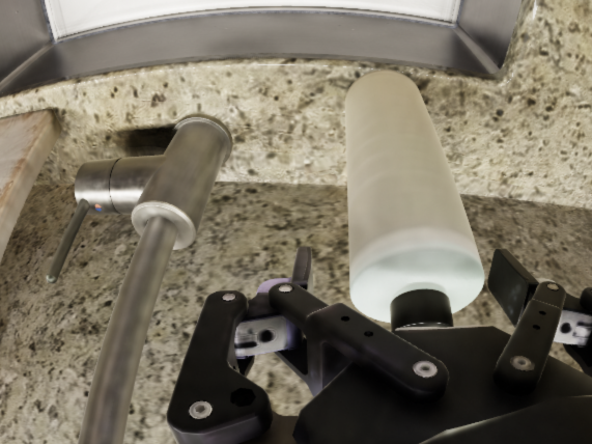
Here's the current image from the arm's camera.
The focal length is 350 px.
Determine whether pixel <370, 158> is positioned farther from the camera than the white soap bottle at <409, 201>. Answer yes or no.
Yes
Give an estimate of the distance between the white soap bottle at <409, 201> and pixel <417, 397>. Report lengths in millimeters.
~94 millimeters
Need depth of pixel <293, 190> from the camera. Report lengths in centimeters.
~33.0 centimeters
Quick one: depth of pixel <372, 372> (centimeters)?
~7.6 centimeters
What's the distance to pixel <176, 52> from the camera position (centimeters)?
~27.8 centimeters
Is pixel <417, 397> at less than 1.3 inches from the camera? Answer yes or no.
No
